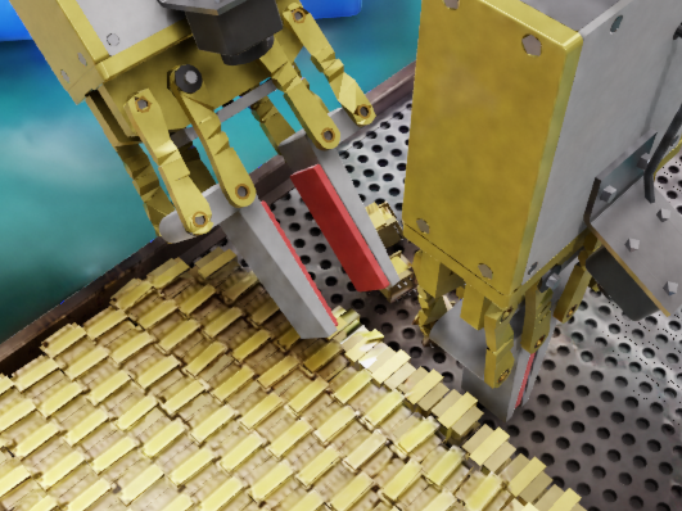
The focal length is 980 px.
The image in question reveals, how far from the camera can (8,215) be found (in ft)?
1.534

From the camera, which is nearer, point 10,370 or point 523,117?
point 523,117

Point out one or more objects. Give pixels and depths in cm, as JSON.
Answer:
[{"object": "yellow component", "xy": [130, 302], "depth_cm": 41.2}]

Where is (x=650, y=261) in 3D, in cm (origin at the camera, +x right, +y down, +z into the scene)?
(8.8, 0.2, 28.1)

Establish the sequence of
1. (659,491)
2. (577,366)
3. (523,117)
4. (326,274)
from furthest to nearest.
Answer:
(326,274) > (577,366) > (659,491) > (523,117)

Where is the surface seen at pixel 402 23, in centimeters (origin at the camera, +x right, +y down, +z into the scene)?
(3.6, -13.4, 56.5)

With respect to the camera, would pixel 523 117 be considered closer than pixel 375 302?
Yes

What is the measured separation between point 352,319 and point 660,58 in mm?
191

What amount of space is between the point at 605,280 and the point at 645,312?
14 millimetres

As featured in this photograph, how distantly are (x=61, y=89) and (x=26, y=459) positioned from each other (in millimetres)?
230

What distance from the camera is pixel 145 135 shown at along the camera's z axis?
340 millimetres

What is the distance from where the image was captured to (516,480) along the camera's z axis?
364 mm

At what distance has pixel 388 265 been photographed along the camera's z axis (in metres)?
0.390

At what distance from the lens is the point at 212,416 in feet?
1.243

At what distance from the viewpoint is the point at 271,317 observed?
0.410 metres

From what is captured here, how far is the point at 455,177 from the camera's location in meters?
0.257

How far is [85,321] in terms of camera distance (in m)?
0.420

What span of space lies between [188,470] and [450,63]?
199mm
